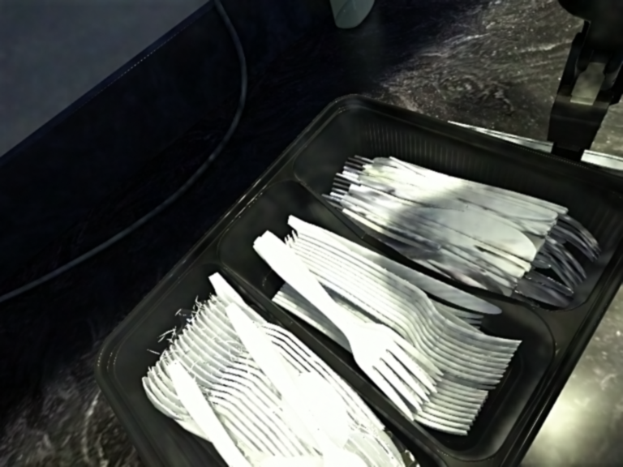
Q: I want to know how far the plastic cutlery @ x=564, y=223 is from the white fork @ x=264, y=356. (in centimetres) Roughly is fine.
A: 22
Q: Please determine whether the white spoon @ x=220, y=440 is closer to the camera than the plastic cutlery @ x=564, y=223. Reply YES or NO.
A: YES
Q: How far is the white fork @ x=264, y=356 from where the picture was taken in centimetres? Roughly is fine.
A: 24
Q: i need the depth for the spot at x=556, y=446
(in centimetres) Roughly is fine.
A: 22
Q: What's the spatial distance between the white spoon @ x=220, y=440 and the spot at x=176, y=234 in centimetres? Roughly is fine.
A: 25
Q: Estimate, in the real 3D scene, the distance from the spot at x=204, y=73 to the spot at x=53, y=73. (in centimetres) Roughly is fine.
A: 16
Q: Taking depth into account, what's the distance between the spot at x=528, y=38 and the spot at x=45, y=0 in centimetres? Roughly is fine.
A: 50
